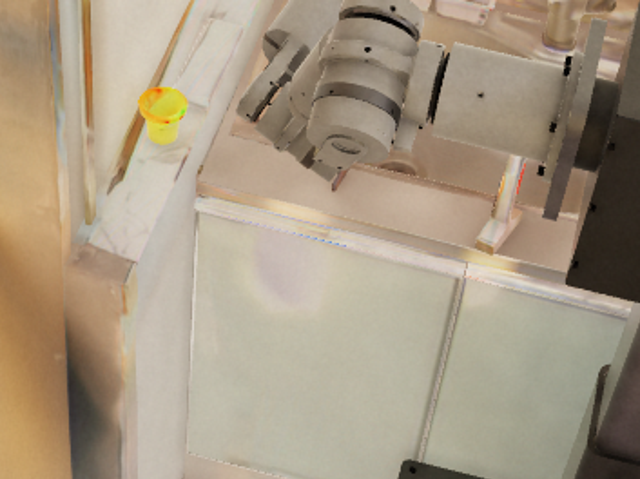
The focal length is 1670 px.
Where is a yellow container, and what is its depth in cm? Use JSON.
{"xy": [165, 104], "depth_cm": 220.4}
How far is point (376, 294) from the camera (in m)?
2.366
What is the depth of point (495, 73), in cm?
160.3
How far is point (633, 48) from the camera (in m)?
1.569
